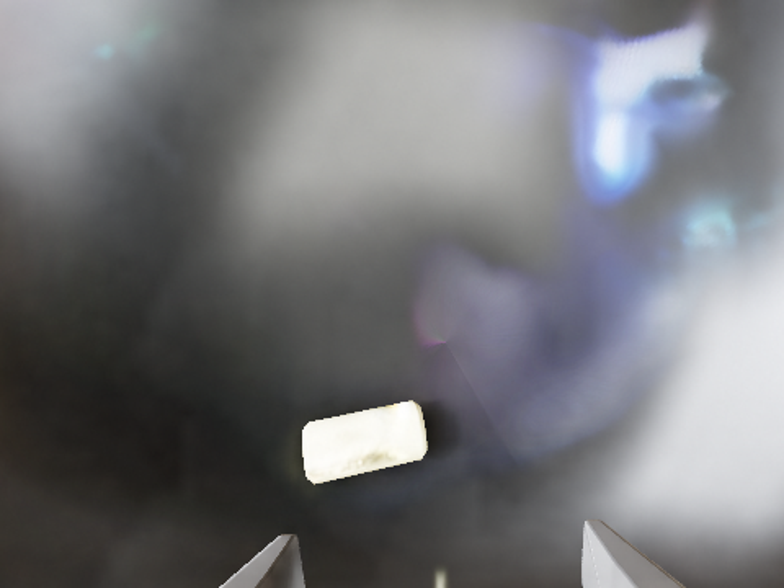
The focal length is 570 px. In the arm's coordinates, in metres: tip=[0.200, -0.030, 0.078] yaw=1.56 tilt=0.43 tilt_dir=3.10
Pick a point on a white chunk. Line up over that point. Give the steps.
White chunk: at (407, 441)
Spot straight below the gripper: (440, 452)
Gap right in the image ≈ -0.011 m
Gap up in the image ≈ 0.008 m
Image right, in the arm's axes = (cos(yaw), sin(yaw)) = (cos(1.56), sin(1.56)) = (0.011, 1.000)
Image up, in the arm's axes = (-sin(yaw), cos(yaw)) = (-1.000, 0.011)
Move = gap right × image right + gap up × image up = -0.011 × (0.011, 1.000) + 0.008 × (-1.000, 0.011) = (-0.008, -0.011) m
Target = tip + move = (0.200, -0.030) + (-0.008, -0.011) = (0.192, -0.041) m
Length of the move = √((-0.008)² + (-0.011)²) = 0.014 m
Lined up before moving (within 0.02 m)? 0.014 < 0.02, so yes
